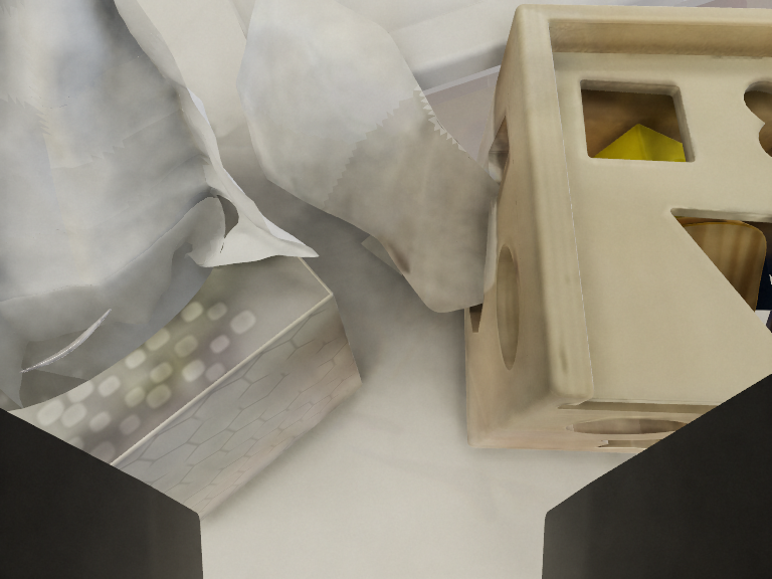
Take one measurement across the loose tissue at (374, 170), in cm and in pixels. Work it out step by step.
Physical size ≈ 15.1 cm
Edge pixels: (254, 5), (472, 305)
Size in the image = √((472 - 254)² + (305 - 5)²) = 371 px
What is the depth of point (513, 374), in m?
0.157
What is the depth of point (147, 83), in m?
0.108
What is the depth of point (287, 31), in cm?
16.7
